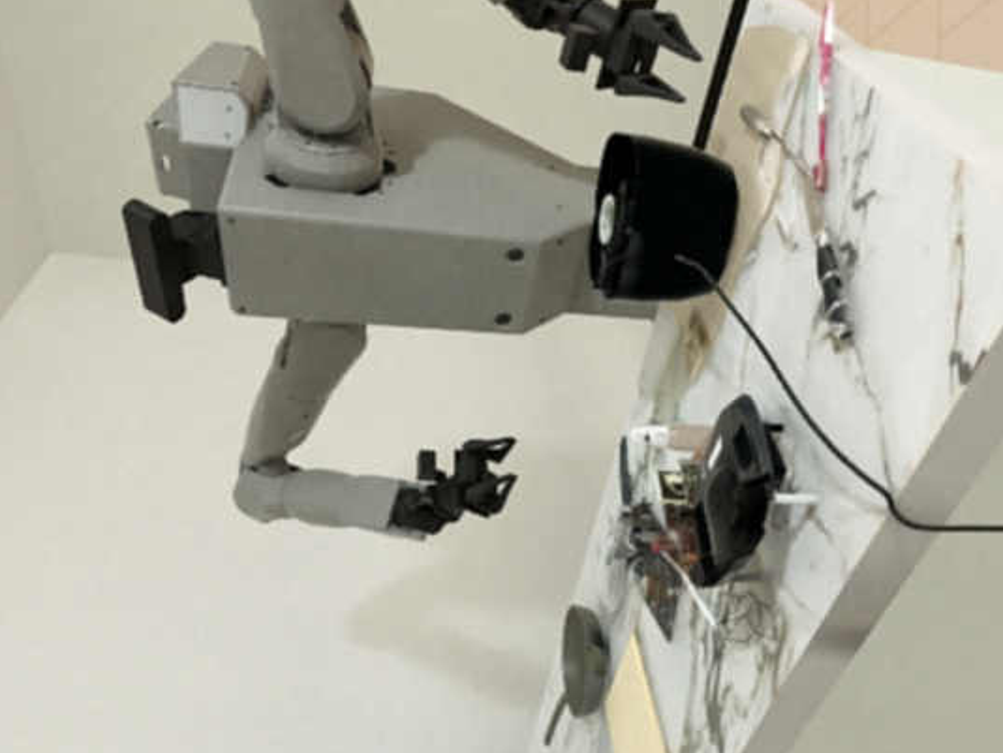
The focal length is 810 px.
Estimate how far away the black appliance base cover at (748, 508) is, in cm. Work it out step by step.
True span ≈ 17.6 cm
Endpoints: (720, 585), (780, 424)
Span in pixels = √((780 - 720)² + (585 - 424)²) = 172 px
Depth = focal length · true span / span in pixels = 810 · 17.6 / 172 = 82.9 cm
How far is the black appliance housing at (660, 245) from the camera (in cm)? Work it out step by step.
True span ≈ 18.1 cm
Endpoints: (652, 304), (675, 142)
Span in pixels = √((675 - 652)² + (304 - 142)²) = 164 px
Depth = focal length · true span / span in pixels = 810 · 18.1 / 164 = 89.4 cm
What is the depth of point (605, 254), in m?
0.972
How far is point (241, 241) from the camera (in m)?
1.056
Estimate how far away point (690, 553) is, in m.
1.033
